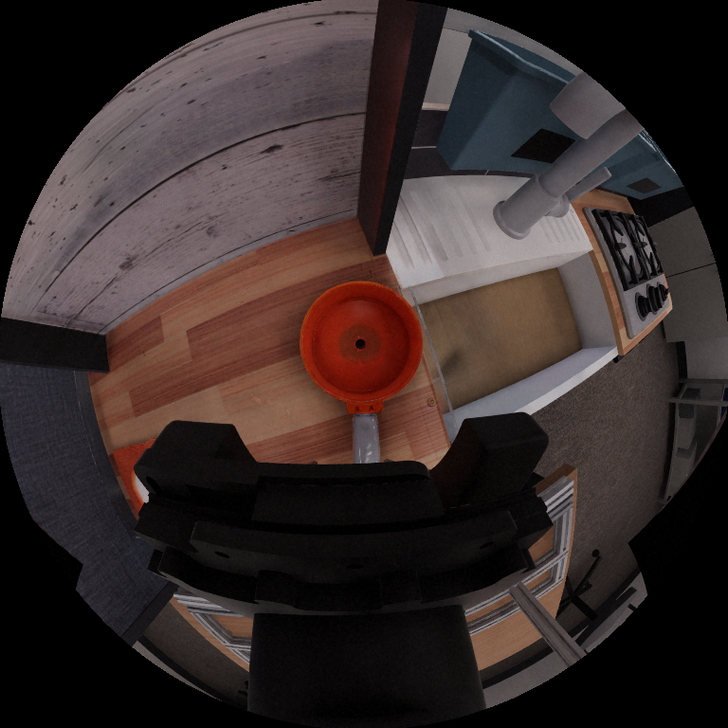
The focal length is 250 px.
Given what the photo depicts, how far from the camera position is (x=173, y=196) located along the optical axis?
99 mm

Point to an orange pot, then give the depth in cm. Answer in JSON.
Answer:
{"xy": [361, 336], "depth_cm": 20.6}

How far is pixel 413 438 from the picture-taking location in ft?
0.691

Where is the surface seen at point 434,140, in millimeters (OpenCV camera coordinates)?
(65, -204, 161)

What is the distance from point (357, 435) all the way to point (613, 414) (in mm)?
1458

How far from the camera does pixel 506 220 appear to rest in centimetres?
21.0

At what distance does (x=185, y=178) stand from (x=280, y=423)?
19.6 centimetres

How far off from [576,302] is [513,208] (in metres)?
0.242

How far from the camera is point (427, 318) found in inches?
12.71

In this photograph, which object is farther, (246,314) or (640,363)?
(640,363)

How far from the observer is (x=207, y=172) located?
3.80 inches

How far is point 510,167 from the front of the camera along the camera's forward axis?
16.6cm

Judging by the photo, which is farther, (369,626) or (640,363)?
(640,363)

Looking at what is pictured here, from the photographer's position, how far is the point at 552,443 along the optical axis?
0.790m

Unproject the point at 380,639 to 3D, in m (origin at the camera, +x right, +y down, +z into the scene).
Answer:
(0.003, 0.049, 0.025)

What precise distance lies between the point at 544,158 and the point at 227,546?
32.3 cm

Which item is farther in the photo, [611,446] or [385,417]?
[611,446]

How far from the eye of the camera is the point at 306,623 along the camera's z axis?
2.9 cm

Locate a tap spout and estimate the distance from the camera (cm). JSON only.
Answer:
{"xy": [564, 174], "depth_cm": 11.9}
